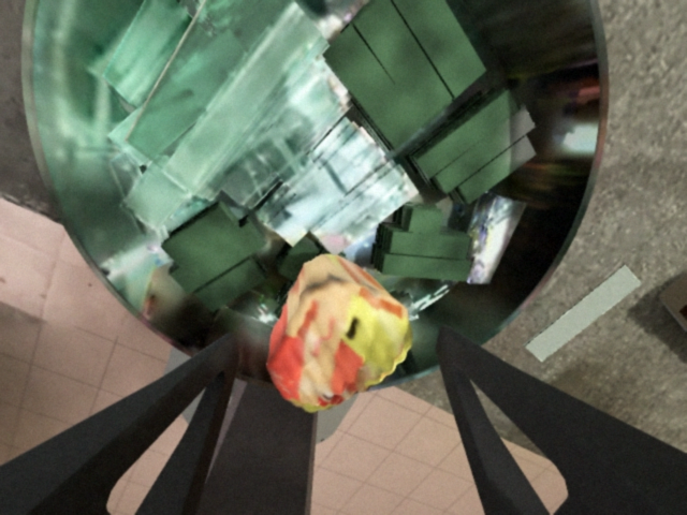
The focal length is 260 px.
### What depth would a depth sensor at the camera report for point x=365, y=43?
11 cm

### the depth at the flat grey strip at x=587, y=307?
21 cm

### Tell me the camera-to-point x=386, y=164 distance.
13 cm

